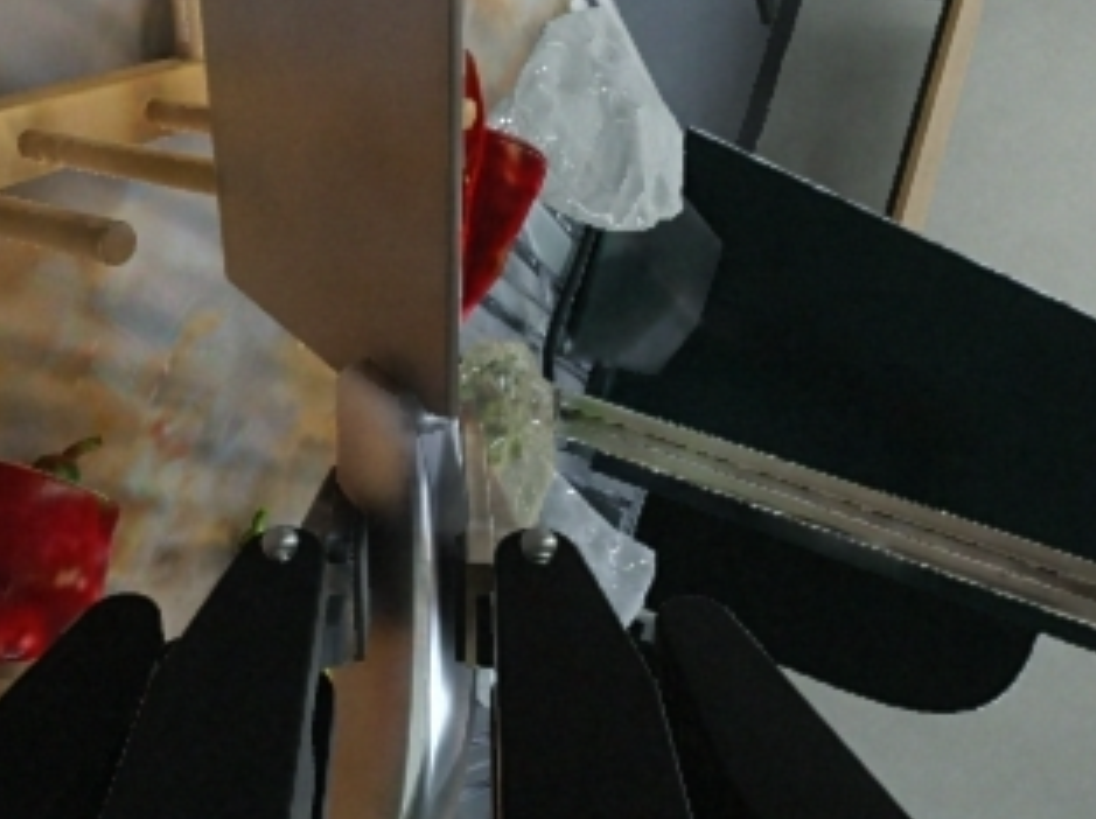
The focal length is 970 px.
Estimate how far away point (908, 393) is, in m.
0.672
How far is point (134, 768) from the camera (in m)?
0.098
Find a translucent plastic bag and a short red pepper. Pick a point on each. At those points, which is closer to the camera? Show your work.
Translucent plastic bag: pixel (593, 75), depth: about 53.4 cm
Short red pepper: pixel (1, 603), depth: about 26.9 cm
Comparison: 26.9 < 53.4
Closer: short red pepper
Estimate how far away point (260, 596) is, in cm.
12.1
